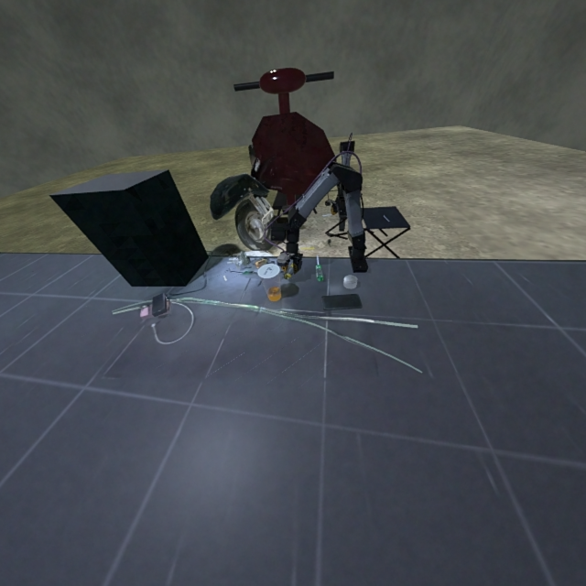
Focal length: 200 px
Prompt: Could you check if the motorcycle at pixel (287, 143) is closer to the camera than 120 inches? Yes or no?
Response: Yes.

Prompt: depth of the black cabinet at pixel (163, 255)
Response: It's roughly 33.8 inches from the lens.

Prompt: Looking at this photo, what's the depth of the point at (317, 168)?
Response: The point at (317, 168) sits about 53.4 inches away.

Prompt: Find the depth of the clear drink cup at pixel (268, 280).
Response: Roughly 30.2 inches.

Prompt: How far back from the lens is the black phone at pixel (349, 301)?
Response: 31.9 inches or so.

